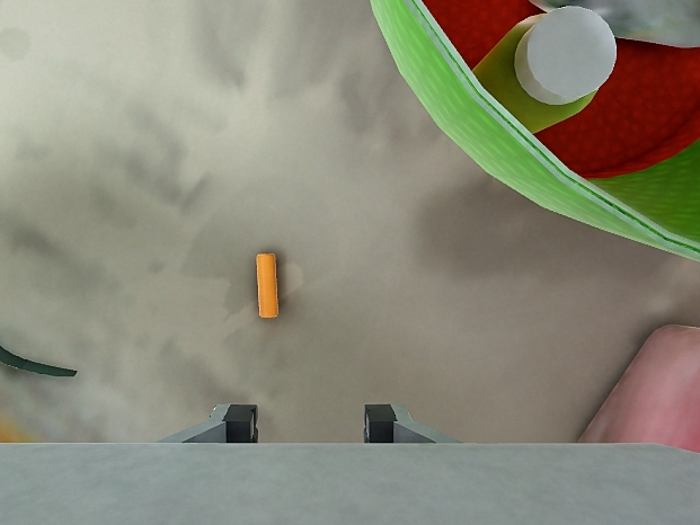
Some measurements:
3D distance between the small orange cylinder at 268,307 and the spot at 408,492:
21.5cm.
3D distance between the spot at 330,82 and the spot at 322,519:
28.0cm.
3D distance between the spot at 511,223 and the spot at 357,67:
15.4cm.
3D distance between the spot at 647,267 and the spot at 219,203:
30.6cm.
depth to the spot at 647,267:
33.0cm.
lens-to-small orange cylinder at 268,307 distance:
29.9cm.
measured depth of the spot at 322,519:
8.6cm.
